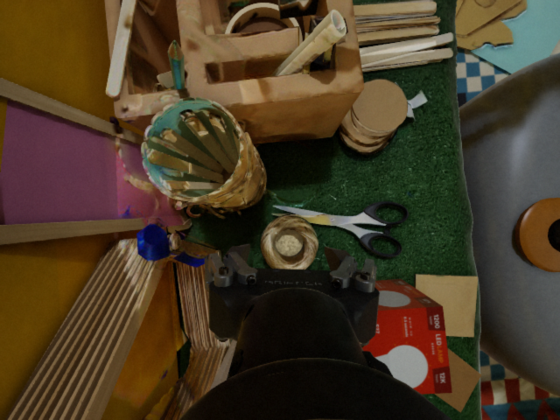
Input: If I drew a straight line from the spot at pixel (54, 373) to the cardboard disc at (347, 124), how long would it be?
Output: 30cm
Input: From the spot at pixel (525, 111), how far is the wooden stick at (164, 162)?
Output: 45cm
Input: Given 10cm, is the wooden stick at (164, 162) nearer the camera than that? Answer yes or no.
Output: no
